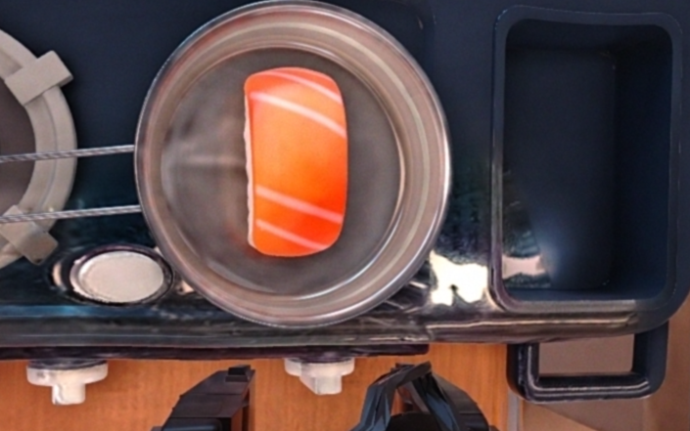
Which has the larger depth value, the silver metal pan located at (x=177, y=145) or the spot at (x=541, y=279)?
spot at (x=541, y=279)
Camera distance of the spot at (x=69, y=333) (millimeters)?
218
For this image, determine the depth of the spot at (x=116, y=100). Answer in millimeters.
227
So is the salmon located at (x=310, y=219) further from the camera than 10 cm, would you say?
yes
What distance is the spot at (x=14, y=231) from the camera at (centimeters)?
20.9
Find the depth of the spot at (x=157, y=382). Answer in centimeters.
26.8
